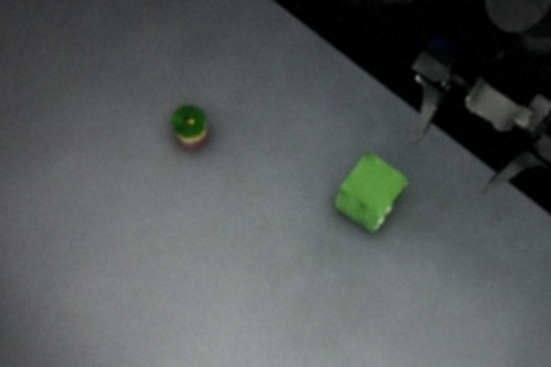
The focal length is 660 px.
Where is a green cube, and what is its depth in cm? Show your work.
Position in the image: (380, 186)
Edges: (351, 218), (388, 165)
Span in pixels = √((388 - 351)² + (218 - 165)²) = 65 px
True span ≈ 8.2 cm
Distance from the camera = focal length × true span / span in pixels = 660 × 8.2 / 65 = 83.3 cm
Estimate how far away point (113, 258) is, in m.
0.801
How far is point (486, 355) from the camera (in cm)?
80.9
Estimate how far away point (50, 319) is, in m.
0.774
